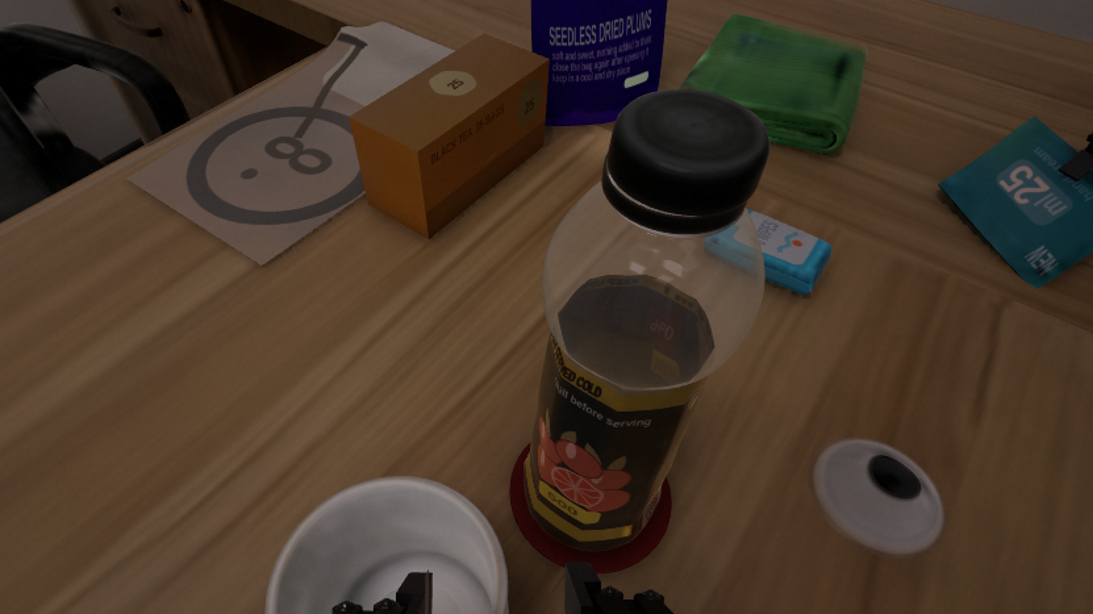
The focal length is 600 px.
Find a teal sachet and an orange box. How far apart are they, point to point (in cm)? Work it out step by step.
Teal sachet: at (1092, 208), depth ≈ 44.6 cm
Orange box: at (462, 126), depth ≈ 42.7 cm
Gap across the image ≈ 46.9 cm
Depth gap = 44.6 − 42.7 = 1.9 cm
Straight-line distance = √(gap across the image² + depth gap²) = √(46.9² + 1.9²) = 46.9 cm
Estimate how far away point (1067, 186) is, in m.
0.456
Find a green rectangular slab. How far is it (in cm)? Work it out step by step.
Position in the image: (820, 84)
Opposite edges: (694, 65), (858, 100)
Size in pixels = √((858 − 694)² + (100 − 65)²) = 168 px
True size ≈ 14.7 cm
Depth = focal length × true size ÷ size in pixels = 600 × 14.7 ÷ 168 = 52.5 cm
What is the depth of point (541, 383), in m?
0.261
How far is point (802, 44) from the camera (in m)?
0.586
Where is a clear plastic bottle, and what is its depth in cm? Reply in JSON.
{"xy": [659, 324], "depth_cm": 17.2}
